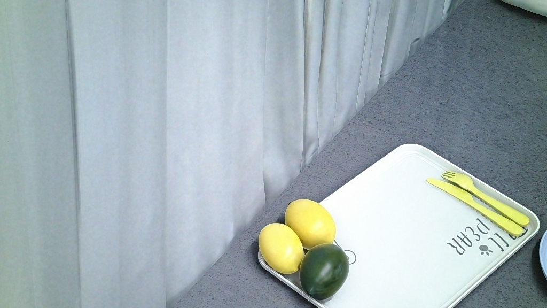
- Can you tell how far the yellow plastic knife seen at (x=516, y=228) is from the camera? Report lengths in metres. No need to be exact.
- 1.7 m
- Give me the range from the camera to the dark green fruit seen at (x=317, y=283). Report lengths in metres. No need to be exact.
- 1.5 m
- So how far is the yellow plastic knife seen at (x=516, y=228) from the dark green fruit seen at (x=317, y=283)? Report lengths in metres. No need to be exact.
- 0.3 m
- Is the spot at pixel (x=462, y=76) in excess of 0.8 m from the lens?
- yes
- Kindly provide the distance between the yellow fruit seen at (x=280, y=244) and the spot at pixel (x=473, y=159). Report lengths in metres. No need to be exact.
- 0.4 m
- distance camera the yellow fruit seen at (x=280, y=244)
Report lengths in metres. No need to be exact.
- 1.6 m
